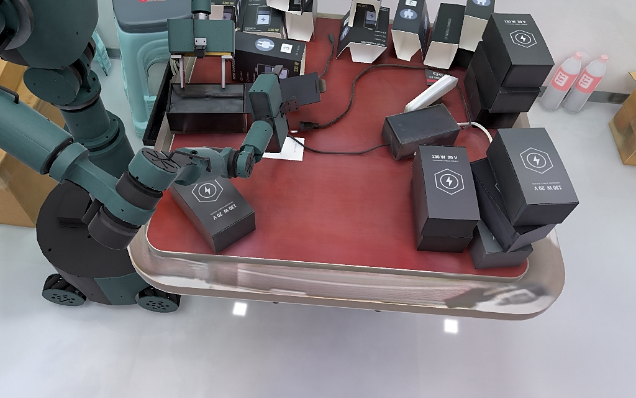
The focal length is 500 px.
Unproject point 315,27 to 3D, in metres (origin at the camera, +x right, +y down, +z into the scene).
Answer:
(-0.008, -0.506, 1.481)

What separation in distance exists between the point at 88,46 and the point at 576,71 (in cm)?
203.6

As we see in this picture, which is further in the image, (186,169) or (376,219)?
(376,219)

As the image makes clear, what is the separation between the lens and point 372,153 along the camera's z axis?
48.28 inches

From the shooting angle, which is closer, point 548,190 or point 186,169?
point 186,169

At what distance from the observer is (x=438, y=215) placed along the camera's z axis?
0.96 metres

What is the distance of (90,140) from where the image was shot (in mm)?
1284

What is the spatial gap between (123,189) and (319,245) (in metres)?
0.50

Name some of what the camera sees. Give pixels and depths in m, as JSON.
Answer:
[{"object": "water bottle", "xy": [579, 88], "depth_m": 2.353}]

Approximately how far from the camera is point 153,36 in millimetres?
1846

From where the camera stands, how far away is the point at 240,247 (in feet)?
3.47

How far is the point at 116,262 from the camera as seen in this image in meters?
1.57

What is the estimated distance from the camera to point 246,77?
1.31 m

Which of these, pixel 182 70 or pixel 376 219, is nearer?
pixel 376 219

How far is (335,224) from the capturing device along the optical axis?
1.10 meters

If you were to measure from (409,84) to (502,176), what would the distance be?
48.1 centimetres

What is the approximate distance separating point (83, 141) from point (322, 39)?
0.71 metres

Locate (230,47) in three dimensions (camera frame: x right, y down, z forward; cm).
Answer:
(-20.8, -35.7, 118.3)
